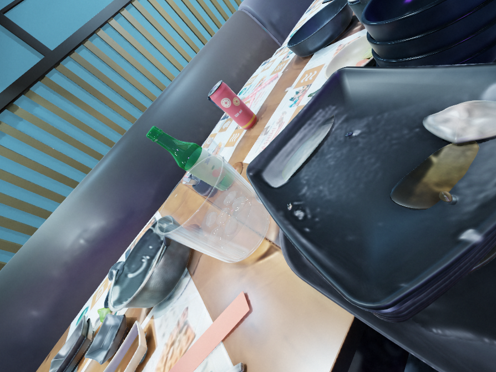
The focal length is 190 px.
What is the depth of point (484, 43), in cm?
17.1
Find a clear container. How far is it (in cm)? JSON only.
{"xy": [206, 192], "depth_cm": 35.5}
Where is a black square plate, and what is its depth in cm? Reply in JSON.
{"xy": [448, 177], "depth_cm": 10.0}
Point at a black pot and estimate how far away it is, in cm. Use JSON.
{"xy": [158, 251], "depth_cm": 46.6}
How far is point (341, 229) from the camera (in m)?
0.121
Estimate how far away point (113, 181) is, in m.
1.172
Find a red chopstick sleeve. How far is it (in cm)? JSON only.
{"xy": [232, 319], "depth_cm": 24.0}
